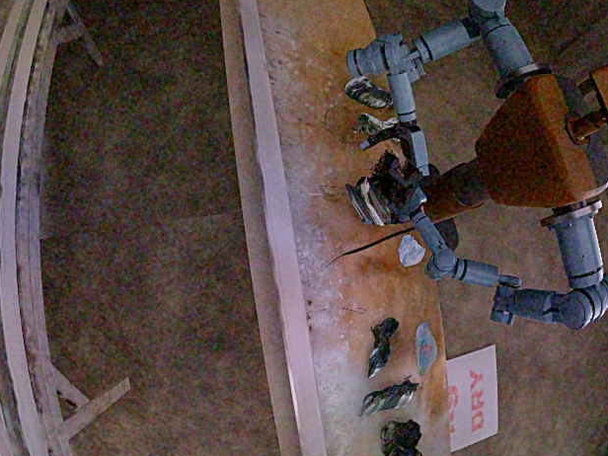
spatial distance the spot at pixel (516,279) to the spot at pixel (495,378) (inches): 53
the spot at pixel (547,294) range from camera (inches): 29
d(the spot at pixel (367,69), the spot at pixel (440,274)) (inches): 23
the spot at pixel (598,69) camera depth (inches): 18
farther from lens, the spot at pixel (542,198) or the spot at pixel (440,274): spot at pixel (440,274)
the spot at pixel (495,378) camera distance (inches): 74
